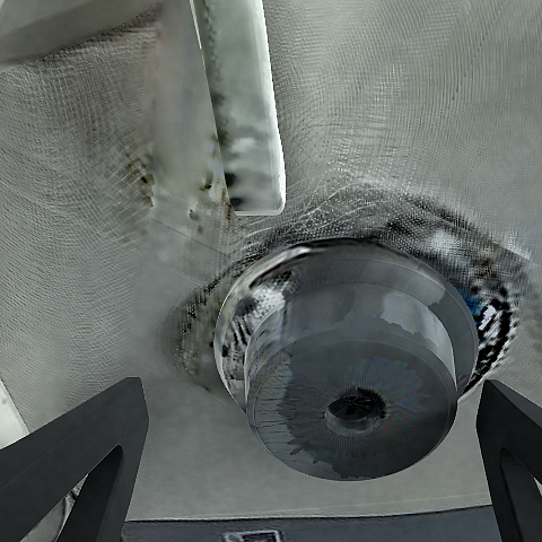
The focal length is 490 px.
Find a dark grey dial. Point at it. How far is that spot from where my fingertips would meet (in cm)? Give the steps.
Where the fingertips would meet: pixel (313, 399), depth: about 11.3 cm
Dark grey dial: pixel (308, 386), depth: about 10.3 cm
Ahead = object depth - fingertip depth = 10.3 - 11.3 = -1.0 cm
Right of the fingertips: about -0.1 cm
Down from the fingertips: about -0.5 cm
Distance = sqrt(ahead^2 + right^2 + down^2) = sqrt((-1.0)^2 + (-0.1)^2 + (-0.5)^2) = 1.1 cm
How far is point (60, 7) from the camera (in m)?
0.107
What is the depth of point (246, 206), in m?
0.092
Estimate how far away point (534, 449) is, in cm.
8.6
